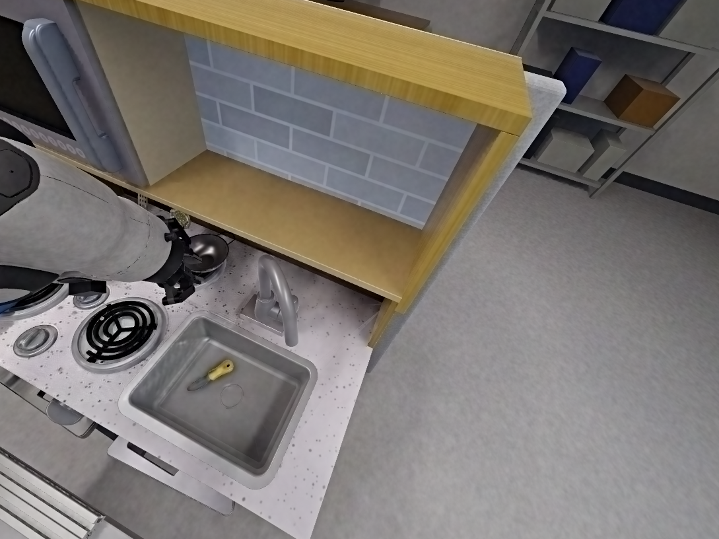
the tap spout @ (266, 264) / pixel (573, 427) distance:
138 cm
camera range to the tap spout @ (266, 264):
37 cm
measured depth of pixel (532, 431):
116 cm
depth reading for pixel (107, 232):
23 cm
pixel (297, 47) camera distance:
18 cm
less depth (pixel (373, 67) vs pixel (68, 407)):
Pixel (373, 67)
